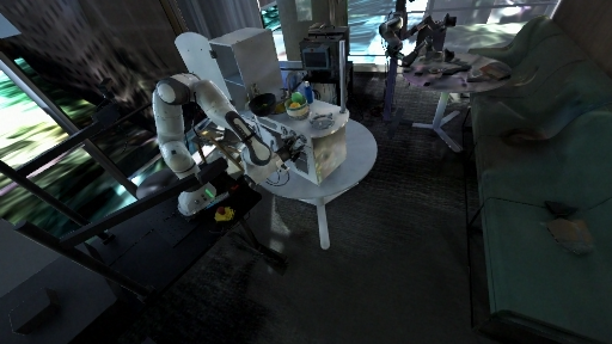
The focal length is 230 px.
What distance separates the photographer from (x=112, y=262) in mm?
1137

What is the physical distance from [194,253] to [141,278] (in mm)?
243

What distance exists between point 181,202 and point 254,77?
82.6 cm

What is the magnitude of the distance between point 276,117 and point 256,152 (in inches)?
17.84

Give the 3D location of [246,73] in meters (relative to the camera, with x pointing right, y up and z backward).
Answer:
(-0.340, 0.566, -1.305)

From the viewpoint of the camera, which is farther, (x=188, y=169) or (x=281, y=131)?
(x=281, y=131)

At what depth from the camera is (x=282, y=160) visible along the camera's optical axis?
1121 millimetres

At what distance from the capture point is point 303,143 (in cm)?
125.6

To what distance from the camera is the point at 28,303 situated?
89.2 cm

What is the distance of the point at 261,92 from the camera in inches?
56.19

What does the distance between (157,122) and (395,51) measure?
6.991 ft

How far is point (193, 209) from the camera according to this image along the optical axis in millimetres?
1257

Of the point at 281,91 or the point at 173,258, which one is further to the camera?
the point at 281,91

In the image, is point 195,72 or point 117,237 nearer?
point 117,237

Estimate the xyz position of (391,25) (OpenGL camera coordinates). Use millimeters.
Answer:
(762, 1306, -2028)

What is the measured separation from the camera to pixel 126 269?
1102 millimetres

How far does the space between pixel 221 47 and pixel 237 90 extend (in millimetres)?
272

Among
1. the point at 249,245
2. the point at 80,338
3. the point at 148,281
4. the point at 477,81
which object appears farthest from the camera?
the point at 477,81

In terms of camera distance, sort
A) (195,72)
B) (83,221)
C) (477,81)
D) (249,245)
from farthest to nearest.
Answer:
(477,81) > (249,245) > (195,72) > (83,221)

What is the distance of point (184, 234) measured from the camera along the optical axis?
1187 millimetres

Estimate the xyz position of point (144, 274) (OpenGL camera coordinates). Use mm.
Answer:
(-763, -482, -1071)

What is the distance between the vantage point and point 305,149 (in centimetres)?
127.3

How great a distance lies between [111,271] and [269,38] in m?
1.336
